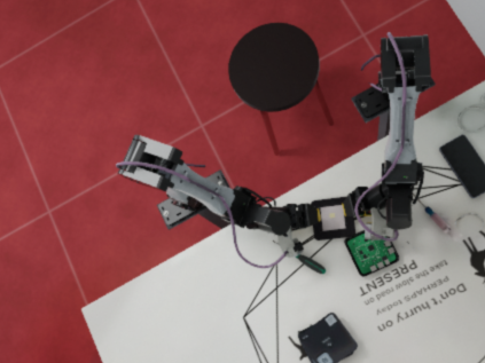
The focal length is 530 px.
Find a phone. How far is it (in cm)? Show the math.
Pixel: (461, 163)
Edge pixels: (455, 175), (481, 158)
Size in pixels = √((481 − 455)² + (175 − 158)²) = 31 px
Real size ≈ 7.7 cm
Distance = focal length × real size / size in pixels = 530 × 7.7 / 31 = 131.6 cm
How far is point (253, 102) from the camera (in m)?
1.84
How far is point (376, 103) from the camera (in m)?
1.44
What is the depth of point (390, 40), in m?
1.05
